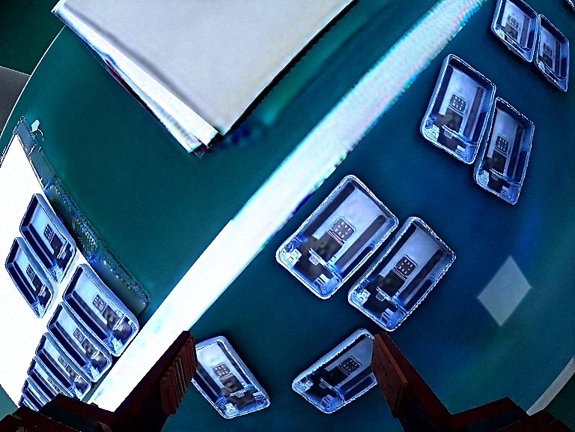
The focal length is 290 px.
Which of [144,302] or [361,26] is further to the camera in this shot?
[144,302]

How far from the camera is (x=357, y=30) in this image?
0.786 feet

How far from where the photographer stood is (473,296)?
0.862 ft

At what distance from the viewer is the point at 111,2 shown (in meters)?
0.225

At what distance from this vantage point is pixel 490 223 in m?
0.255

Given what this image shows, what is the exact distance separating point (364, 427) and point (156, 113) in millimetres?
433

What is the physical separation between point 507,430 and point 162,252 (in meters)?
0.291

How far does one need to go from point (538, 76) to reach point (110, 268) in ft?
1.850

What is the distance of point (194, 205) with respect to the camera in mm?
263

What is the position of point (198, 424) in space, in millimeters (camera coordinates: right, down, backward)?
(-117, 271, -294)

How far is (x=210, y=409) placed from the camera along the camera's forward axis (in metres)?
0.289

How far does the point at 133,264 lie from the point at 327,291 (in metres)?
0.201

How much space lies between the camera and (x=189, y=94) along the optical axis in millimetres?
233

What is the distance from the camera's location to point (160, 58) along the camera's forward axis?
23.1 centimetres

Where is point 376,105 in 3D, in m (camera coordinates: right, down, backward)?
(0.083, -0.102, -0.244)
